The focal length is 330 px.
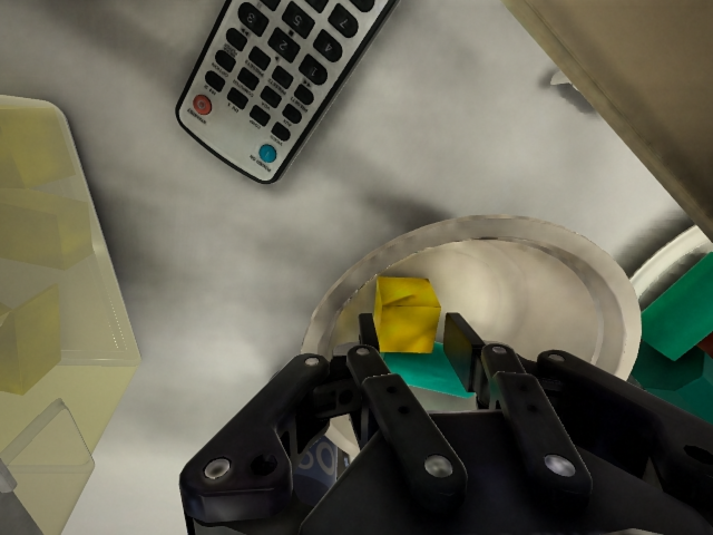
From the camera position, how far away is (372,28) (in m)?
0.124

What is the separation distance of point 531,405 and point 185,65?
184 millimetres

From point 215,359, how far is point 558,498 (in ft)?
0.680

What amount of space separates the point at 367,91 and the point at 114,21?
10.9 cm

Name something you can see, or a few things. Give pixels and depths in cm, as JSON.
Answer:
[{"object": "remote", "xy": [240, 78], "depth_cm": 13.0}, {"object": "yellow cube", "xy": [418, 321], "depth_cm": 16.7}]

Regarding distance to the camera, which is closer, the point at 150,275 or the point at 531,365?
the point at 531,365

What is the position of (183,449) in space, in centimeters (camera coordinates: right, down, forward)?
(-13.7, 14.4, 26.4)

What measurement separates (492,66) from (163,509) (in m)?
0.418

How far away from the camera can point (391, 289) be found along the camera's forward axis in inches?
6.95

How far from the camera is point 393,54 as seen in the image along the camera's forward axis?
147 mm

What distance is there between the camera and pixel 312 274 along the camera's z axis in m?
0.196

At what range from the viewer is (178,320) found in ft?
0.682

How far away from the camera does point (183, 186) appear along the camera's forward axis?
0.560ft

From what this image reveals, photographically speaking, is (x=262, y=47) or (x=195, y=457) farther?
(x=262, y=47)

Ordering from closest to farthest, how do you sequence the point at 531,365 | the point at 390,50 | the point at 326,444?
the point at 531,365, the point at 390,50, the point at 326,444

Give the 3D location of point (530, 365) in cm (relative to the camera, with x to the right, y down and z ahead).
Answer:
(6.5, 3.7, 12.5)

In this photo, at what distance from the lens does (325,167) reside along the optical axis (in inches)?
6.62

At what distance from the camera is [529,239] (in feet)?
0.405
